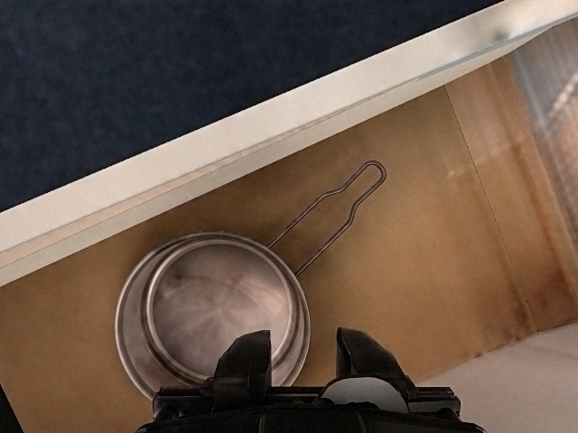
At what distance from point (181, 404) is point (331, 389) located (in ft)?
0.163

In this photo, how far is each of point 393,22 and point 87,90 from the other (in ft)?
1.618

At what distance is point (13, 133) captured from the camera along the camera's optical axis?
0.674 metres

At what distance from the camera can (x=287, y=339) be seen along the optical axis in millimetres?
240

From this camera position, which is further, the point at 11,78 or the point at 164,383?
the point at 11,78

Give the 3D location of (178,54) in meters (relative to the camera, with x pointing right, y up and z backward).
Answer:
(-0.173, 0.254, -0.669)

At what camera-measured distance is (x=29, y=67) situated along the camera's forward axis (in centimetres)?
66.7

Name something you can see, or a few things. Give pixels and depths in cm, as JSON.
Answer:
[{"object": "round metal container", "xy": [184, 283], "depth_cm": 23.8}]

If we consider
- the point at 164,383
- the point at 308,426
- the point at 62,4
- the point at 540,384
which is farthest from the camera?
the point at 62,4

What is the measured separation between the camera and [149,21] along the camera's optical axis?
66.5 cm

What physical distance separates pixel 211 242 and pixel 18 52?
634 mm

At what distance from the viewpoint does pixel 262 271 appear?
23.7cm

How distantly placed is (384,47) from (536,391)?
1.931 ft

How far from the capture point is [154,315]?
0.784 feet

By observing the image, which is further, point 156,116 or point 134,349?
point 156,116

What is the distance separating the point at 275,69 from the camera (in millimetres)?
672

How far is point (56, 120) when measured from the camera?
0.673 meters

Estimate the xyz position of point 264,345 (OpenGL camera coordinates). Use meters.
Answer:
(-0.009, -0.049, -0.162)
